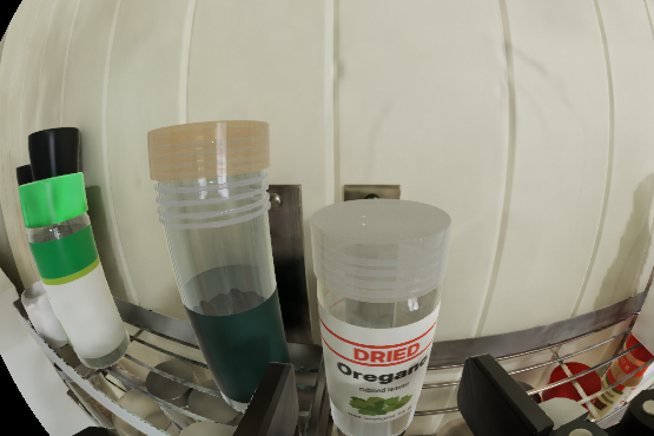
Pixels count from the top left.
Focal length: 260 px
Input: What's the vertical misalignment between the gripper heading and the spot at pixel (x=557, y=358), seen in the wrist cam? Use a full sentence.
Output: For the arm to point straight at the spot at pixel (x=557, y=358), its up/down shift in the gripper's own frame is 0.050 m down.
Input: What's the vertical misalignment between the gripper heading and the lidded jar at pixel (x=249, y=337), seen in the wrist cam? Use a full sentence.
Output: For the arm to point straight at the lidded jar at pixel (x=249, y=337), its up/down shift in the gripper's own frame is 0.001 m up.
Input: What's the vertical misalignment between the gripper heading and the spot at pixel (x=504, y=291), seen in the wrist cam? Use a full sentence.
Output: For the arm to point straight at the spot at pixel (x=504, y=291), its up/down shift in the gripper's own frame is 0.003 m up.
Input: What's the vertical misalignment between the gripper heading and the spot at pixel (x=177, y=404), seen in the wrist cam? Use a full sentence.
Output: For the arm to point straight at the spot at pixel (x=177, y=404), its up/down shift in the gripper's own frame is 0.093 m down.
Input: Measure the sideways offset of the green lidded jar at pixel (x=84, y=310) from the jaws. Use a full sentence.
Output: The horizontal offset in the image from the tool tip to the green lidded jar at pixel (x=84, y=310) is 0.169 m to the left.
Input: Is the lidded jar at pixel (x=249, y=337) sitting left or right of the fingertips? Use a full sentence.
Output: Relative to my fingers, the lidded jar at pixel (x=249, y=337) is on my left.
Input: how far do the fingers have to go forward to get to the green lidded jar at pixel (x=84, y=310)
Use a full sentence.
Output: To be level with the green lidded jar at pixel (x=84, y=310), the gripper must still advance 0.023 m.
Input: how far is the spot at pixel (x=177, y=404) off the gripper centerline, left or right? Use a full sentence.
Output: Taken left-right from the claw, the spot at pixel (x=177, y=404) is located 0.135 m to the left.
